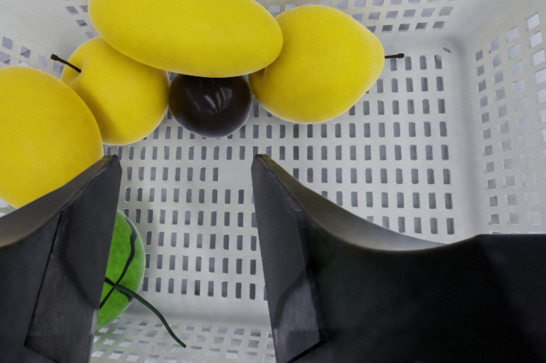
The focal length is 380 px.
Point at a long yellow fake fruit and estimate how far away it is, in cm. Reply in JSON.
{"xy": [198, 18], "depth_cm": 18.6}
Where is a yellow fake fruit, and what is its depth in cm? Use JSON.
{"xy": [304, 69], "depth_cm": 20.6}
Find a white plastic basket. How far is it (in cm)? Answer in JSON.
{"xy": [6, 3], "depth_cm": 24.9}
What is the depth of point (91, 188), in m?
0.113
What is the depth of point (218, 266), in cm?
26.5
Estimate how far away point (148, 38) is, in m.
0.196
